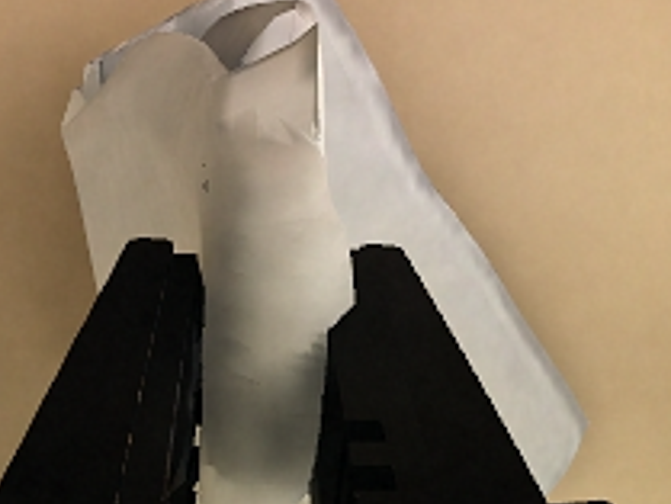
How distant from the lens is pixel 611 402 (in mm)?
225

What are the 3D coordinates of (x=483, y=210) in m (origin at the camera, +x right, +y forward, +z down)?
(0.038, 0.210, -0.011)

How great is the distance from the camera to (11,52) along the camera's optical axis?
0.19 m

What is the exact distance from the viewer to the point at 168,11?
7.50 inches

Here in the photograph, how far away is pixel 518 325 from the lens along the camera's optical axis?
204 mm

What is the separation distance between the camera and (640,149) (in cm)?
21.2

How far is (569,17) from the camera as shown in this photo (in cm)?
20.4

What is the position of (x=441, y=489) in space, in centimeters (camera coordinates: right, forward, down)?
(0.5, 3.9, 1.2)

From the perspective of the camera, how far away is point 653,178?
0.21m

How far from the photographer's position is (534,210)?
21.2 centimetres

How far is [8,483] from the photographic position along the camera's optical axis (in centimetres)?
3.6

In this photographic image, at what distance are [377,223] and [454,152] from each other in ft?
0.13

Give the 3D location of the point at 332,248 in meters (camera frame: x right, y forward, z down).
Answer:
(0.000, 0.054, 0.000)
